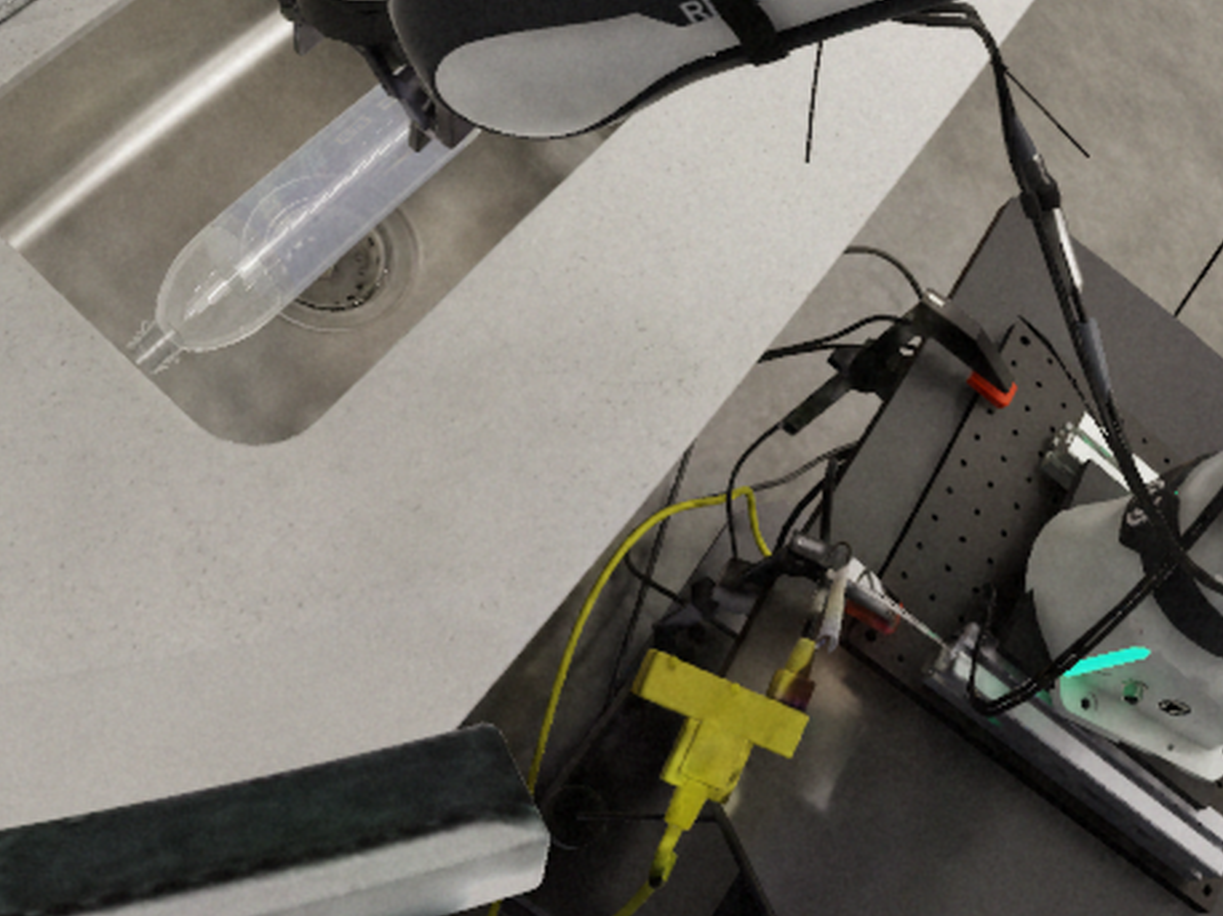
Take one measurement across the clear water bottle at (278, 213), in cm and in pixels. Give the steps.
Actual size ≈ 7.1 cm
Endpoints: (253, 184), (327, 269)
Size in the image = √((327 - 253)² + (269 - 184)²) = 113 px
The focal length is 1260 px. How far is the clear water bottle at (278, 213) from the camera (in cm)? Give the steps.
Distance from the camera = focal length × actual size / size in the image = 1260 × 7.1 / 113 = 79.2 cm
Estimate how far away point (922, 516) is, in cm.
84.4
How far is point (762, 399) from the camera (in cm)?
171.6
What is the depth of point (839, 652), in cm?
80.0
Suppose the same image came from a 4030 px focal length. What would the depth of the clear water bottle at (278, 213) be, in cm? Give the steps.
Distance from the camera = focal length × actual size / size in the image = 4030 × 7.1 / 113 = 253.2 cm
